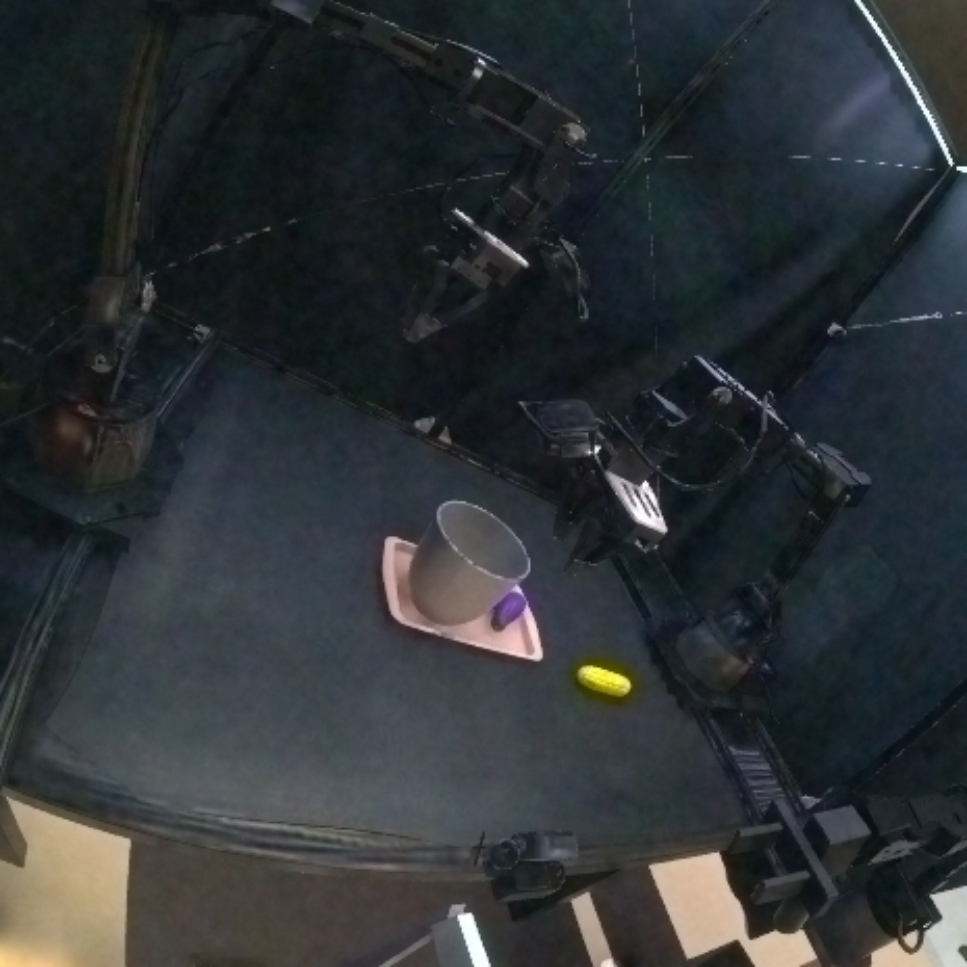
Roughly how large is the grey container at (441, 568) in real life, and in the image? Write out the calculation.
Actual size ≈ 14.8 cm
Edge pixels: (416, 608), (502, 522)
Size in pixels = √((502 - 416)² + (608 - 522)²) = 122 px
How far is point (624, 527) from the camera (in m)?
0.468
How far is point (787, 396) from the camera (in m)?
1.140
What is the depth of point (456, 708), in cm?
52.5
